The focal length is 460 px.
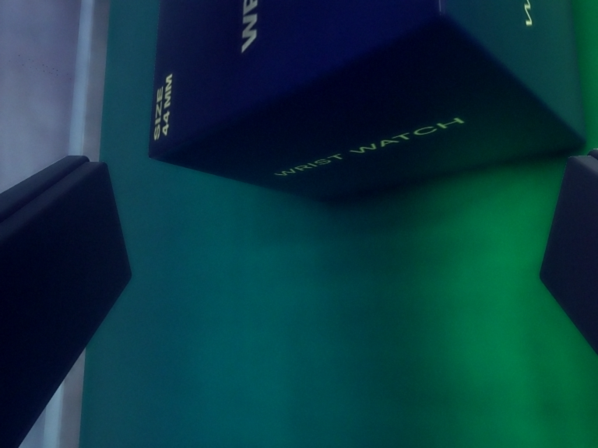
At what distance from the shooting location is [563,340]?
0.115m

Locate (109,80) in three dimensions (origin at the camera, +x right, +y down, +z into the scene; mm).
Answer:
(-152, -115, 371)

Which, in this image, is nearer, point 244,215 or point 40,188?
point 40,188

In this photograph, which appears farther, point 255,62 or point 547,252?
point 255,62

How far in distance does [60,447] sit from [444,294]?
291mm

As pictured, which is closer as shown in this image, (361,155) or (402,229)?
(361,155)

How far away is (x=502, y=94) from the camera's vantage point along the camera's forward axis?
9.1 centimetres

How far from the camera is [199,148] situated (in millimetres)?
123

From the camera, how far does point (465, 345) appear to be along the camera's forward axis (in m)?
0.132

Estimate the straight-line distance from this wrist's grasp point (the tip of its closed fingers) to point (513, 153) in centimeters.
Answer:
7.2

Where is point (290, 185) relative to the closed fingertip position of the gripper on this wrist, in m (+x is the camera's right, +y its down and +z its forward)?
(-0.008, -0.013, 0.080)

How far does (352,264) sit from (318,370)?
42 mm

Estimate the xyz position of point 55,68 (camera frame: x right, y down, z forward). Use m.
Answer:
(-0.202, -0.129, 0.383)

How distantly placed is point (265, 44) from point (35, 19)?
37.4 cm

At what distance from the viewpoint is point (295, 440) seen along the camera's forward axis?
0.569 feet

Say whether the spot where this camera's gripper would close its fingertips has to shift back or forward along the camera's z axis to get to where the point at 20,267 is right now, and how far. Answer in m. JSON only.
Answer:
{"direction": "back", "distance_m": 0.025}

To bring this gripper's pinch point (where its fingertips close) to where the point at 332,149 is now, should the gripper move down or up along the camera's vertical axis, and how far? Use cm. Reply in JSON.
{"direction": "up", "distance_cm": 1.9}

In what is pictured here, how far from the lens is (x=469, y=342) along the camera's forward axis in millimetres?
132

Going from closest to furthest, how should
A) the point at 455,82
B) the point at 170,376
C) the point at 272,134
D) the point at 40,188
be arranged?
the point at 40,188
the point at 455,82
the point at 272,134
the point at 170,376

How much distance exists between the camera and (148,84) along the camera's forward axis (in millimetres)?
316

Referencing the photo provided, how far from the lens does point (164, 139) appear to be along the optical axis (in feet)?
0.409

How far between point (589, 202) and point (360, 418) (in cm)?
11.4

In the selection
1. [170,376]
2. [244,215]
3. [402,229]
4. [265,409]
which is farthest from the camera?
[170,376]

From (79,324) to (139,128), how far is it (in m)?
0.273

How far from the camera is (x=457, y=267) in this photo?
137mm

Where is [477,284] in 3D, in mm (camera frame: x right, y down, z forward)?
(51, 17, 132)

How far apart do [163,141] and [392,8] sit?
0.073m
